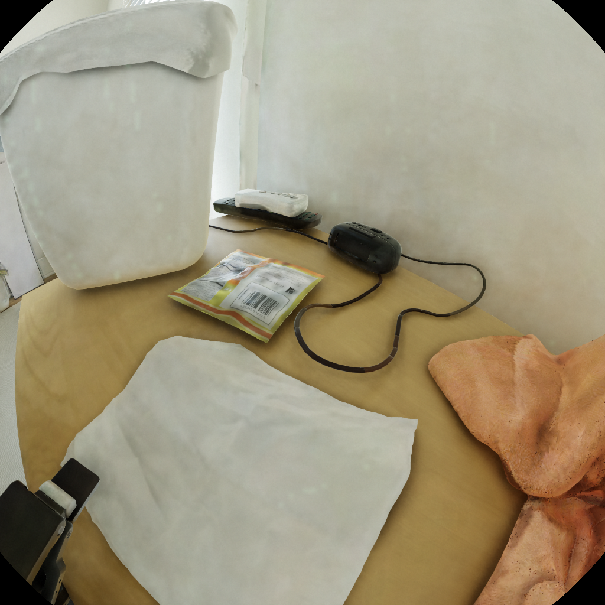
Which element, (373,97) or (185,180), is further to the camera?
(373,97)

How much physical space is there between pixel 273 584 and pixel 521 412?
18.9 centimetres

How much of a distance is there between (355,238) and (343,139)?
184mm

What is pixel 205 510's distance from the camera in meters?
0.116

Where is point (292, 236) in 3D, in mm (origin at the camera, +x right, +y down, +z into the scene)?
(-15, -103, 413)

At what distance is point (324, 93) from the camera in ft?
1.157

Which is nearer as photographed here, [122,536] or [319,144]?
[122,536]

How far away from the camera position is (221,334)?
234mm

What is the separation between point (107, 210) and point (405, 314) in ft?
1.066

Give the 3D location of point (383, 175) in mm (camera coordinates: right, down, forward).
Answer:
(121, -191, 365)

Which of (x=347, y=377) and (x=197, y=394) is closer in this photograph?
(x=197, y=394)

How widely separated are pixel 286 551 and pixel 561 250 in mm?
409

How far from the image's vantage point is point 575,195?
18.5cm

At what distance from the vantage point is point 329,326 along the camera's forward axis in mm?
254

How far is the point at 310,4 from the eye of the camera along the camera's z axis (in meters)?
0.262

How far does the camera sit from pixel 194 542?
0.324 feet

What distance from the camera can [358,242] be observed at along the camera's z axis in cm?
33.1
